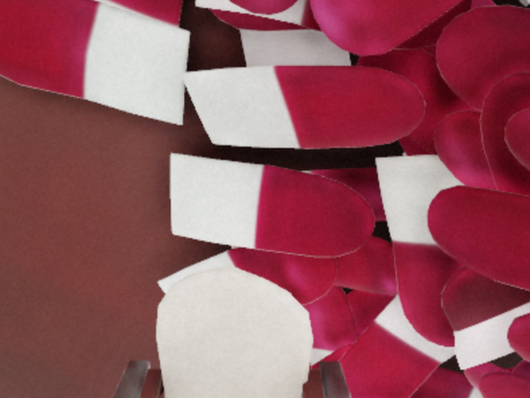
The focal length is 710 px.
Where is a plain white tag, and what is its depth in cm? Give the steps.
Location: (236, 391)
Opposite edges: (161, 369), (309, 369)
Size in pixels = 309 − 161 = 148 px
Real size ≈ 2.3 cm
Depth = focal length × real size / size in pixels = 710 × 2.3 / 148 = 11.0 cm
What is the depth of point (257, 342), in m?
0.104
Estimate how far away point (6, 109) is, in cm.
17.9
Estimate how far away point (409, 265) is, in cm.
17.2
